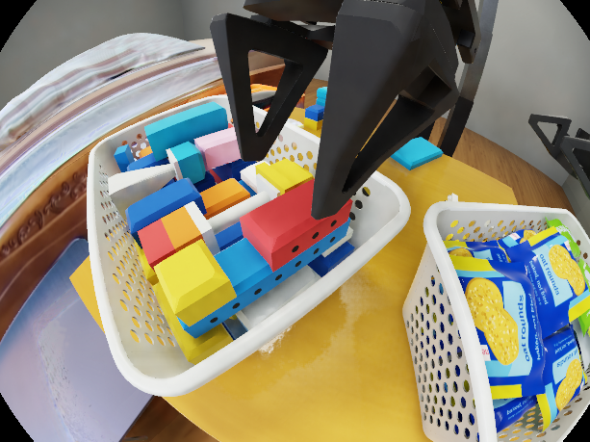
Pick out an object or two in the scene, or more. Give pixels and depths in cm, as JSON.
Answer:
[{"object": "long blue brick", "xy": [244, 268], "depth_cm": 13.2}, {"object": "small yellow brick", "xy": [180, 273], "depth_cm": 10.6}, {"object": "striped bedding", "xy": [103, 65], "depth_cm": 48.9}]

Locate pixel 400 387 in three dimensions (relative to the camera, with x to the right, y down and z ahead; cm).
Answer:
(9.2, 14.6, 15.7)

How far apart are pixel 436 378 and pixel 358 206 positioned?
0.649 ft

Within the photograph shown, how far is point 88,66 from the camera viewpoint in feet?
1.418

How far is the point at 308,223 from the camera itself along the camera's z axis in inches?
5.23

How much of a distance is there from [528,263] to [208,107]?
0.345 m

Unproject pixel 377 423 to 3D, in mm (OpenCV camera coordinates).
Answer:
(68, 168, 137)

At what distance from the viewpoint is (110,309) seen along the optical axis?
91 millimetres

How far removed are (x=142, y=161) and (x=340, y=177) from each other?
0.773 ft

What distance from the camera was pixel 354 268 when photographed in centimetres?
11.5

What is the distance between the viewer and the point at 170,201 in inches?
6.61

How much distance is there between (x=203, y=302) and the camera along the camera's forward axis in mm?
106

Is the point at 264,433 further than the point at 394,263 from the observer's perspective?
No

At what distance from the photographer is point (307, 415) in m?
0.145

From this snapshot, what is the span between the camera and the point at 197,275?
106mm

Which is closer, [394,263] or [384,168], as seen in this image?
[394,263]

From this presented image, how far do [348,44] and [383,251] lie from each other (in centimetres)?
24.5

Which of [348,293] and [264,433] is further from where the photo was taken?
[348,293]
